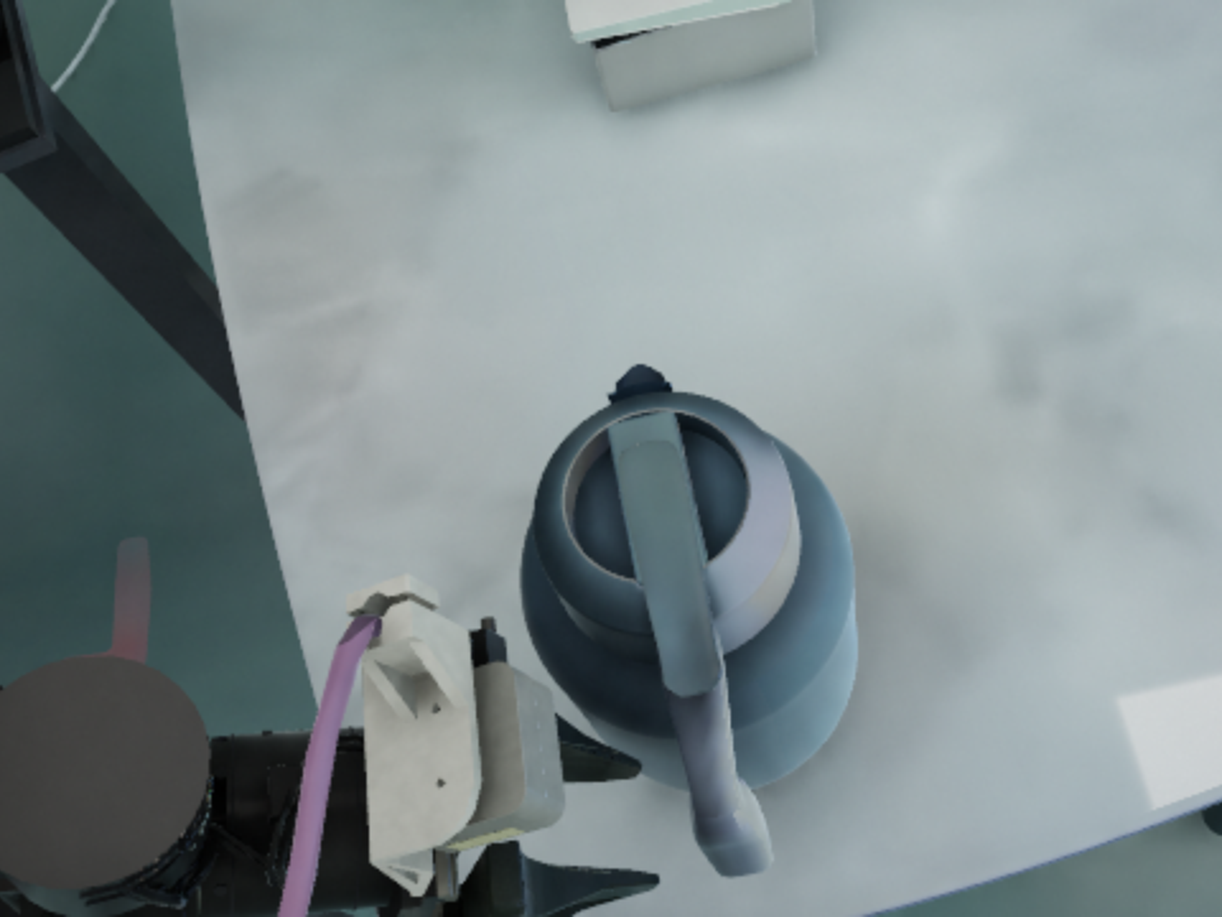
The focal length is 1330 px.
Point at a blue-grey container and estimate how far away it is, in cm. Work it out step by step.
Position in the image: (754, 722)
Endpoints: (586, 718), (834, 500)
Apparent size = sqrt((834 - 586)^2 + (718 - 500)^2) = 330 px
Physical size ≈ 13.1 cm
Depth = focal length * physical size / apparent size = 1330 * 13.1 / 330 = 52.8 cm
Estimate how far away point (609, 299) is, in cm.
77.8
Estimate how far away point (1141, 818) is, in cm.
61.9
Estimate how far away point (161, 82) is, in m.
1.908
